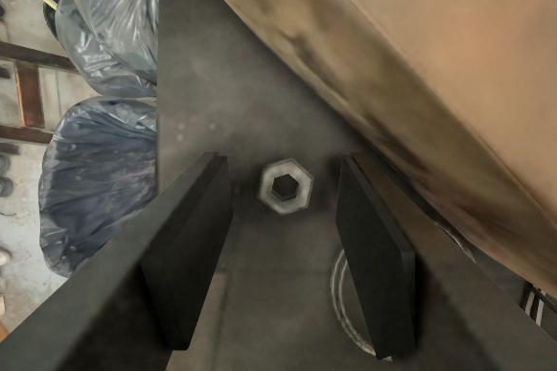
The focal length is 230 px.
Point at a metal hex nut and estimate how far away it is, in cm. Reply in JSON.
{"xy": [271, 200], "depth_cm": 8.1}
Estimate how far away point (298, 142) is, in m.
0.09
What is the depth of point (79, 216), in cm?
57.4
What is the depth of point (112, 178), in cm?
66.3
